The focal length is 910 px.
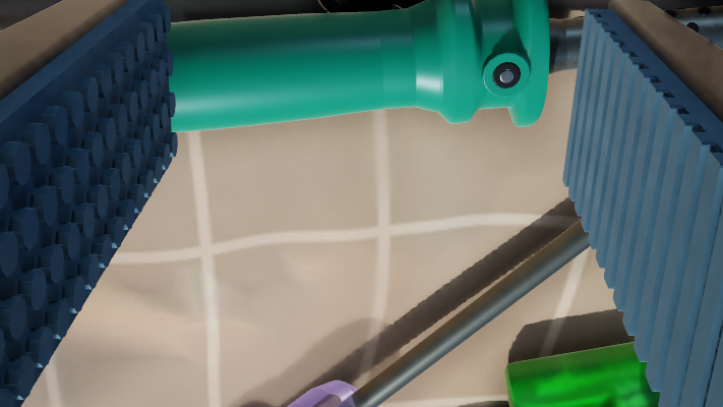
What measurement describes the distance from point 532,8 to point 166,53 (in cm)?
7.6

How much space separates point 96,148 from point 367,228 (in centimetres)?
12.4

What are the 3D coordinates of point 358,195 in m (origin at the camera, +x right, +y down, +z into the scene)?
(-0.001, -0.002, 0.201)

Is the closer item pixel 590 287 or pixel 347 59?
pixel 347 59

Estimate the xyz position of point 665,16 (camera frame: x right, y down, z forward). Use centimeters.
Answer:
(3.3, -2.0, 10.0)

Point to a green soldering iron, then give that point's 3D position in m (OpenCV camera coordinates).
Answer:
[427,66], at (0.012, -0.025, 0.165)

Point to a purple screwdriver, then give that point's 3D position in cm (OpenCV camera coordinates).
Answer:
(344, 399), at (-0.4, 4.5, 20.8)

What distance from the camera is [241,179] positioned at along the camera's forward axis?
200 mm

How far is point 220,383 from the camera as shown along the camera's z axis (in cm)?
22.2

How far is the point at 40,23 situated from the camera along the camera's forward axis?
87 mm

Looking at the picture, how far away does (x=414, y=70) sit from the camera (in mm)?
165

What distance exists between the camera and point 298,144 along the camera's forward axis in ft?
0.643

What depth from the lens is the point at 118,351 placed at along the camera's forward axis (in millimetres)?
219

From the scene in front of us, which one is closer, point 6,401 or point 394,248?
point 6,401

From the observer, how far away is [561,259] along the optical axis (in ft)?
0.639

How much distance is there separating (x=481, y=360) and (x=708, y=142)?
15.7 centimetres

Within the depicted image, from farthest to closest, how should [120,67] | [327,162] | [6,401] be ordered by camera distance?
1. [327,162]
2. [120,67]
3. [6,401]

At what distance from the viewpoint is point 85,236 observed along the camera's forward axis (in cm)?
8.1

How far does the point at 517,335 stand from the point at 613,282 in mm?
128
